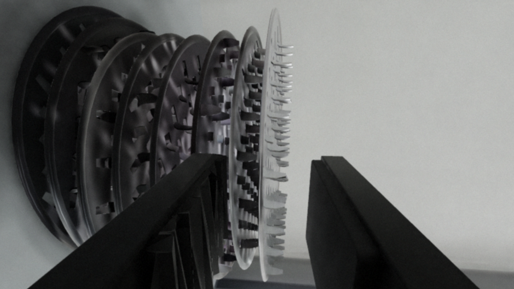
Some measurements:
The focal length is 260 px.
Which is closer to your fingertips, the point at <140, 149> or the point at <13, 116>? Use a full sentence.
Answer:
When the point at <140, 149> and the point at <13, 116> are compared by distance to the fingertips, the closer is the point at <140, 149>.
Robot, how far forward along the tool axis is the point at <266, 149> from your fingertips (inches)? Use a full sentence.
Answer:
In the gripper's forward direction, the gap from the tips to the point at <266, 149> measures 0.3 inches.
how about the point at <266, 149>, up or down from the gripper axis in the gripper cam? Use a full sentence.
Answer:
To point straight at the point at <266, 149>, the robot's hand shifts in its camera picture up.
